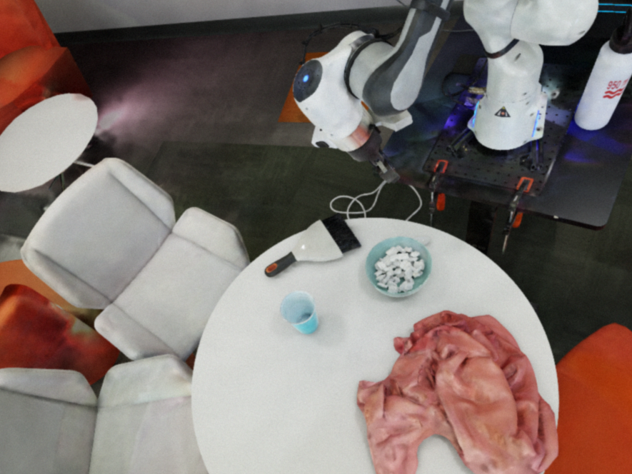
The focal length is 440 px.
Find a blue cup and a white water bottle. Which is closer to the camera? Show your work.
Blue cup: at (301, 312), depth ≈ 122.2 cm
White water bottle: at (619, 71), depth ≈ 100.2 cm
Comparison: 100.2 < 122.2
Closer: white water bottle
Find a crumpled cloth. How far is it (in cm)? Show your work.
Location: (450, 370)
Edge pixels: (366, 426), (536, 380)
Size in pixels = √((536 - 366)² + (426 - 380)²) = 176 px
Actual size ≈ 38.4 cm
Depth = focal length × actual size / size in pixels = 440 × 38.4 / 176 = 96.0 cm
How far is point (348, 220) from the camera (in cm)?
134.2
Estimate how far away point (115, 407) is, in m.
1.597
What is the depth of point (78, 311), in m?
1.886
